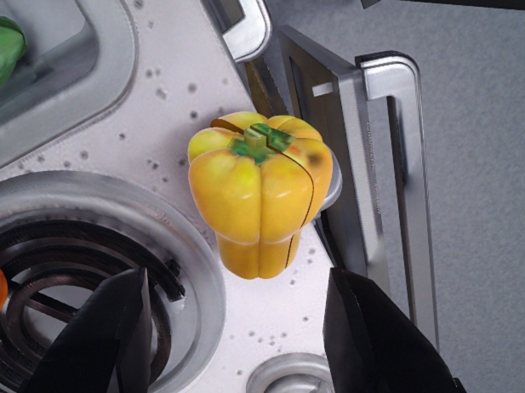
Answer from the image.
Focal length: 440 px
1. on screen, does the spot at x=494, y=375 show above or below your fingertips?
below
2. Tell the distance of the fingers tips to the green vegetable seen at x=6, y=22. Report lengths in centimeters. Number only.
15.9
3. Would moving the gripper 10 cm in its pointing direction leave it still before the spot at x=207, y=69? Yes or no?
no
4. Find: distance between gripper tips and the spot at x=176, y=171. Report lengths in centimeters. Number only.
7.4
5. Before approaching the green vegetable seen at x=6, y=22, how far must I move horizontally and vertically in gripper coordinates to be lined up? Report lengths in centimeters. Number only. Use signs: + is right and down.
-10.0, -7.0
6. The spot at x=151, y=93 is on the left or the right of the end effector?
left
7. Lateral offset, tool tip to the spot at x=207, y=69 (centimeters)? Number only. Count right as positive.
-1.1
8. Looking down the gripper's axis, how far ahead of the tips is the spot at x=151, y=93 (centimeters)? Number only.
6.9
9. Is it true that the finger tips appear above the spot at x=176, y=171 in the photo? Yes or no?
no
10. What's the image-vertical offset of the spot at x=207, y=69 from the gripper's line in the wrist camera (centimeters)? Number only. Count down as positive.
-5.5
